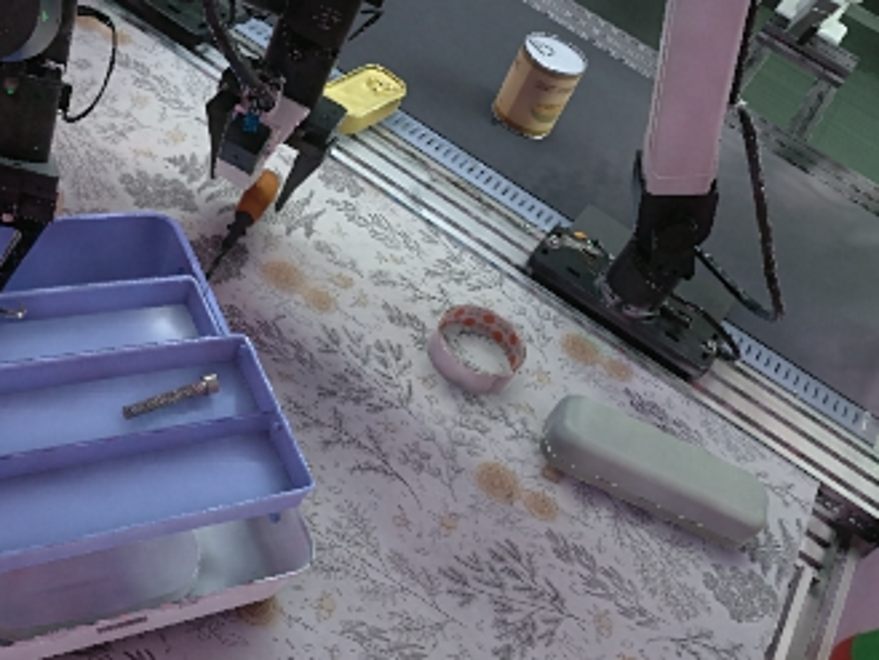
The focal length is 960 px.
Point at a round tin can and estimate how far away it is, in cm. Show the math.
Position in the image: (538, 108)
Edge pixels: (515, 133), (562, 40)
Size in pixels = √((562 - 515)² + (133 - 40)²) = 104 px
True size ≈ 11.0 cm
Distance from the camera = focal length · true size / size in pixels = 960 · 11.0 / 104 = 101.5 cm
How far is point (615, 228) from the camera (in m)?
1.017
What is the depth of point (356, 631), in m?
0.665
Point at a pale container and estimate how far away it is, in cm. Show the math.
Position in the image: (728, 511)
Edge pixels: (545, 419), (766, 523)
Size in pixels = √((766 - 545)² + (523 - 419)²) = 244 px
True size ≈ 19.5 cm
Distance from the camera = focal length · true size / size in pixels = 960 · 19.5 / 244 = 76.7 cm
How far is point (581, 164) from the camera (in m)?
1.093
